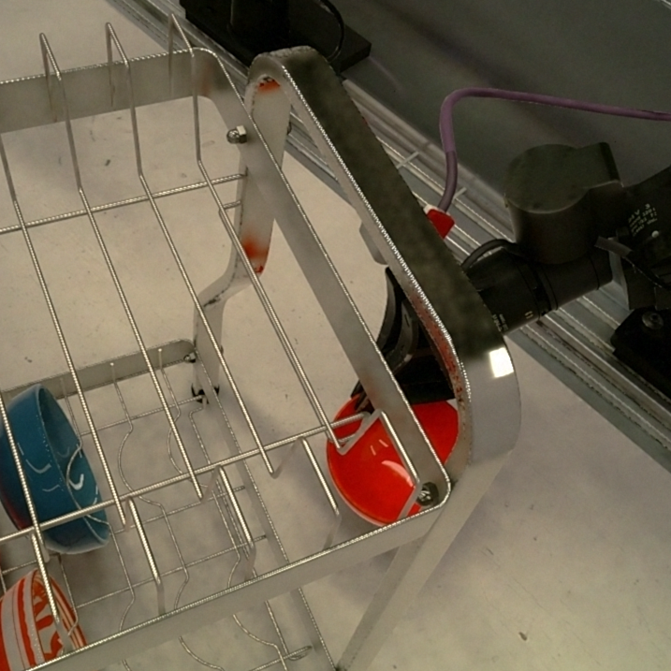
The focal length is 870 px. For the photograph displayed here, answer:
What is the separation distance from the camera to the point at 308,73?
34.4cm

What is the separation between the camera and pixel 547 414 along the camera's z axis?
0.77 m

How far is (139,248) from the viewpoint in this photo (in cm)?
80.8

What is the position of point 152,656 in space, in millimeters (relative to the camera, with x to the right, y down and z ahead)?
(-130, 227, 613)

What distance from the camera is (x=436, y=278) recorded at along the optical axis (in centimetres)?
29.6

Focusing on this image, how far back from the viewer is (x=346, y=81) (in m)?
0.98

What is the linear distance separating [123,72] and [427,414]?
371mm

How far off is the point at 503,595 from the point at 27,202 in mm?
554

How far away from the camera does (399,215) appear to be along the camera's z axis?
1.016 ft

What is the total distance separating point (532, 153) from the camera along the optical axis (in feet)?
1.84

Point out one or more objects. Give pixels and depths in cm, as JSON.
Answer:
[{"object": "silver dish rack", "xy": [483, 422], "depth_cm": 28.6}]

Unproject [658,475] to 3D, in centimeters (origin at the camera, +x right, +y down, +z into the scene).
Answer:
(28.0, 12.2, 75.4)

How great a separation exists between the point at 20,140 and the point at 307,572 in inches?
27.41

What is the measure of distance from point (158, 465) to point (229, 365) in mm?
110

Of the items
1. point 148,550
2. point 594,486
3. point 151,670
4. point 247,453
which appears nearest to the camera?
point 148,550

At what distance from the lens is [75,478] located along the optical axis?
0.64 m

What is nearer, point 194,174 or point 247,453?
point 247,453

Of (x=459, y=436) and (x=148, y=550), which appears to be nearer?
(x=148, y=550)
